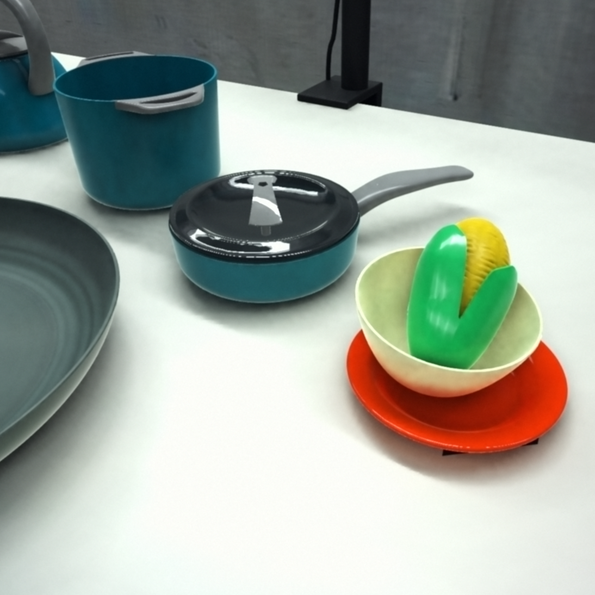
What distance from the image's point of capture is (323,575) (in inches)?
8.51

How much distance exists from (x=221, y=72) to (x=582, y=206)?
98.6 centimetres

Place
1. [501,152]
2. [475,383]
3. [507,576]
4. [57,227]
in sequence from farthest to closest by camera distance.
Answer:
[501,152], [57,227], [475,383], [507,576]

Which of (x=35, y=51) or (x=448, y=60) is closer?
(x=35, y=51)

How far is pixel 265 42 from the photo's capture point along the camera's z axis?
1169 millimetres

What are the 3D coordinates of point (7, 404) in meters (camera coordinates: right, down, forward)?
(-0.130, 0.048, 0.277)

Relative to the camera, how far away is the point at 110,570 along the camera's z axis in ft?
0.719

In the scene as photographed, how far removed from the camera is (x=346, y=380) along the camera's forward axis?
29.5cm

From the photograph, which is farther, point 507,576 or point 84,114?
point 84,114

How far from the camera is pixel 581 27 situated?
86.6cm

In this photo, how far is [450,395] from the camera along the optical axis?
0.873 feet

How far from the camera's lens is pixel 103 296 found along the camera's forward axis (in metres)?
0.319

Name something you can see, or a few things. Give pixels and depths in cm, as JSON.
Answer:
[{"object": "teal pot", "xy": [134, 102], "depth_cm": 37.8}, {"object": "cookware", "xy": [299, 209], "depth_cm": 37.2}, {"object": "toy corn cob", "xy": [442, 304], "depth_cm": 25.5}]

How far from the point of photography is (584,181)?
0.467m

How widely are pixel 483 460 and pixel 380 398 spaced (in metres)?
0.048

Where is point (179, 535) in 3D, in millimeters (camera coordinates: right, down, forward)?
(-43, 88, 230)

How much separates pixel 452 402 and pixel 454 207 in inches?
7.80

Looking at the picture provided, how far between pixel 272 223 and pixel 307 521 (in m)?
0.161
